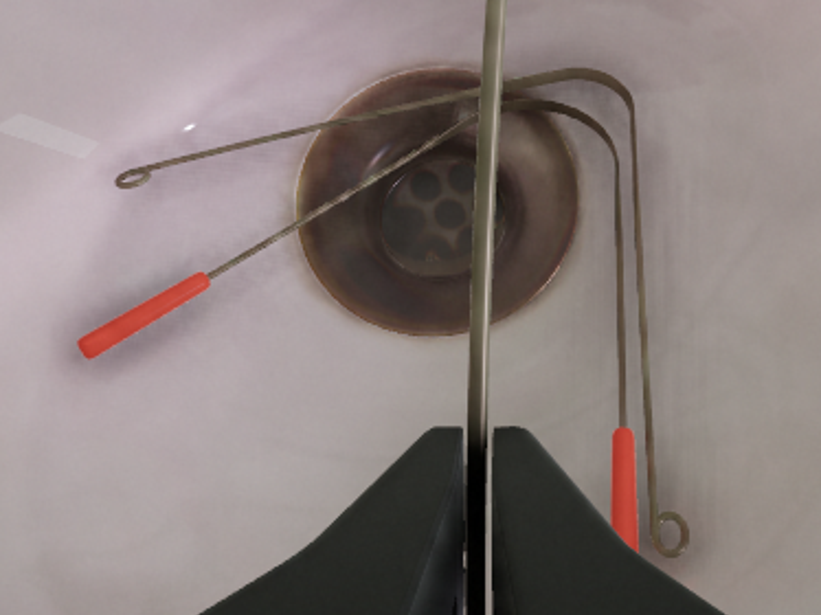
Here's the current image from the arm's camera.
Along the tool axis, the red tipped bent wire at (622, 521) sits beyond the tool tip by 105 millimetres.
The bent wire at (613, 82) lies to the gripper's right.
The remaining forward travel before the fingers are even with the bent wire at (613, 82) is 214 millimetres.
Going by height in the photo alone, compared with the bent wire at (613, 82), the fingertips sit lower.
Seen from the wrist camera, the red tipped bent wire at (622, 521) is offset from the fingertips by 26 millimetres to the right.
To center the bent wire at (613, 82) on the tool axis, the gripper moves 32 millimetres to the right and 29 millimetres down.
